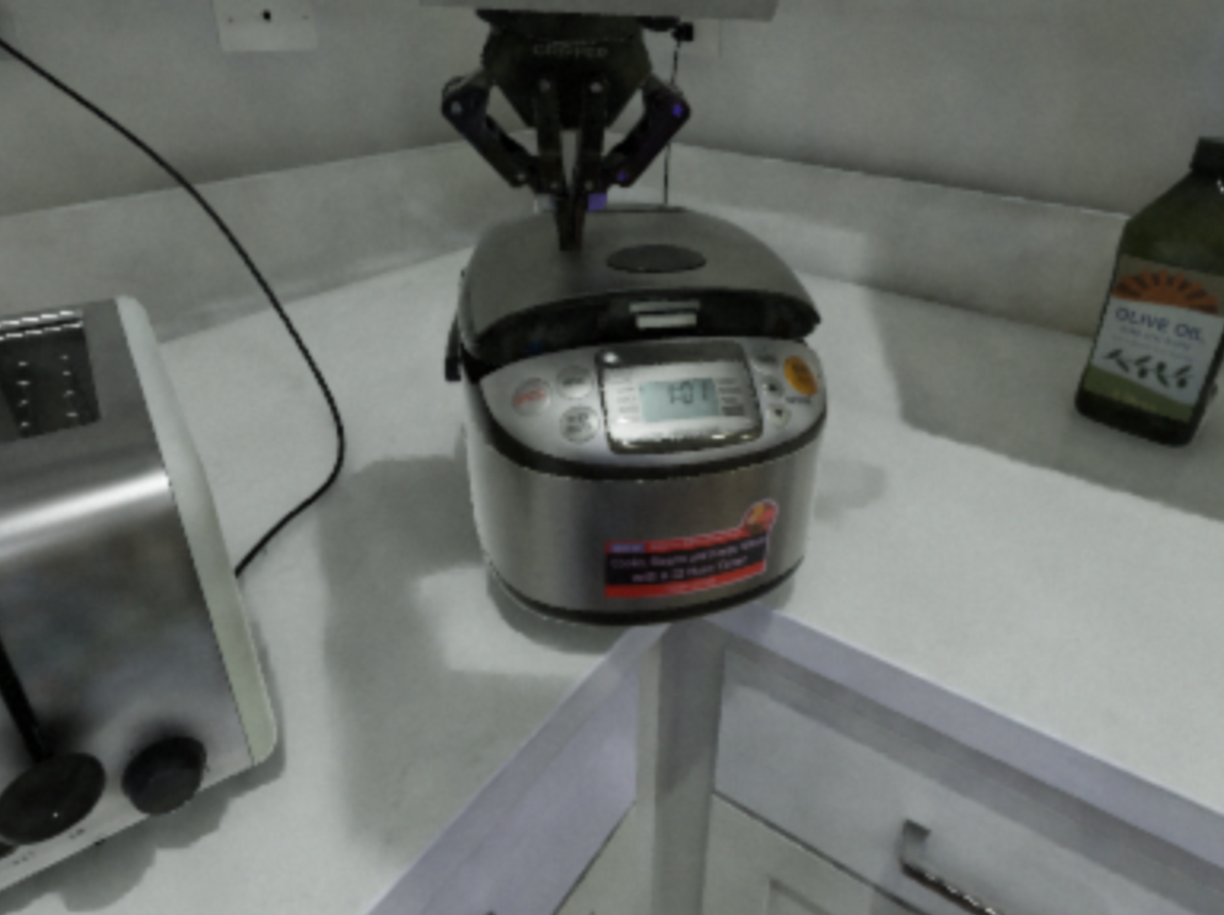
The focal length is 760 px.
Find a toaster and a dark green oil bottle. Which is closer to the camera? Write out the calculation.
Toaster: pixel (30, 528), depth ≈ 27.4 cm
Dark green oil bottle: pixel (1203, 255), depth ≈ 65.4 cm
Comparison: 27.4 < 65.4
Closer: toaster
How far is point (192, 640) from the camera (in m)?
0.318
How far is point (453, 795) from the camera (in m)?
0.378
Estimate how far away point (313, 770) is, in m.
0.386
